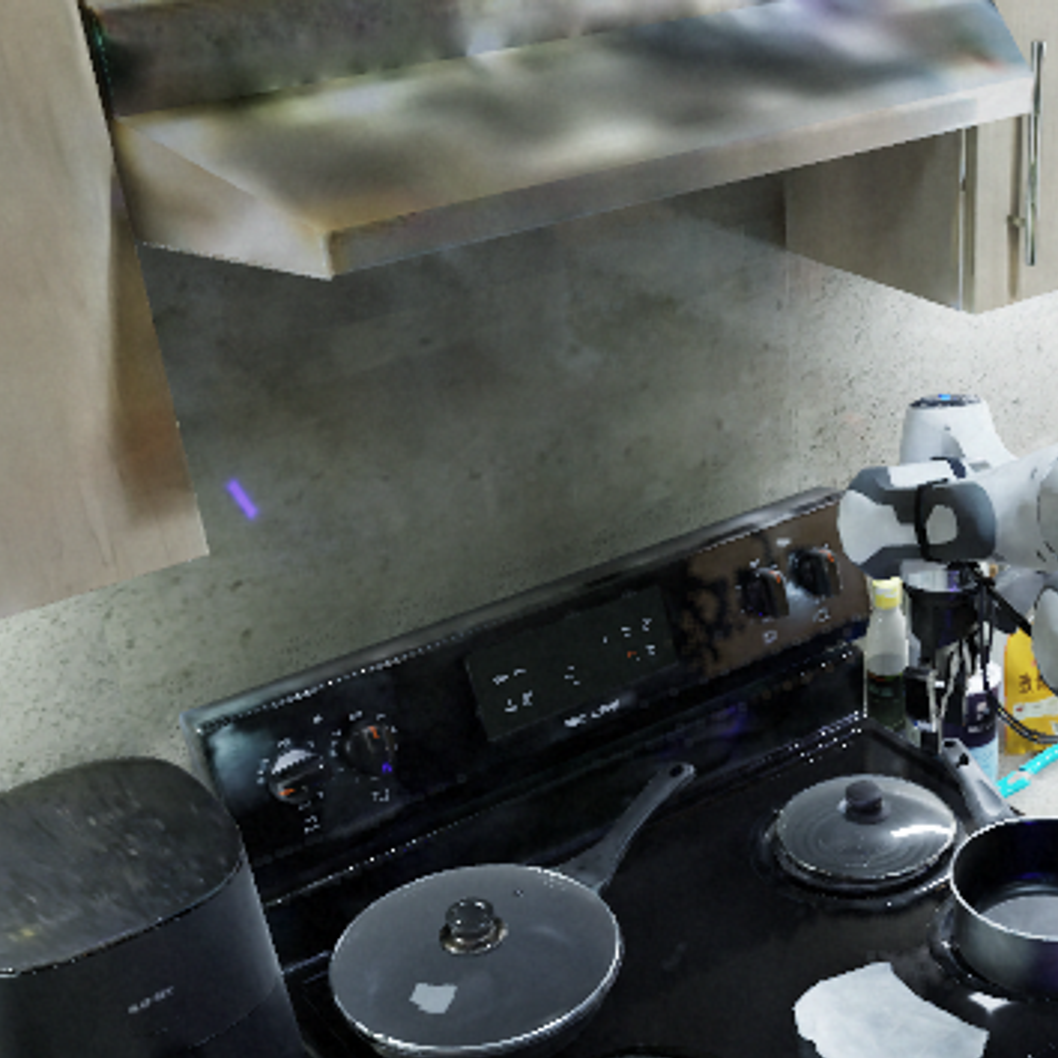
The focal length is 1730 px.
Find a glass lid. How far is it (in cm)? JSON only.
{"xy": [387, 978], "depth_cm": 156.0}
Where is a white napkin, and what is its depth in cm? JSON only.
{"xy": [877, 1035], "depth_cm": 160.3}
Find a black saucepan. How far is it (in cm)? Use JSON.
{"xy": [1023, 913], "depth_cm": 172.8}
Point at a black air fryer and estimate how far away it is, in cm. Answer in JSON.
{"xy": [82, 975], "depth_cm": 138.3}
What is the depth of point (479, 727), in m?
1.715
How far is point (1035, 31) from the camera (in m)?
1.581
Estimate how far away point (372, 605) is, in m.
1.746
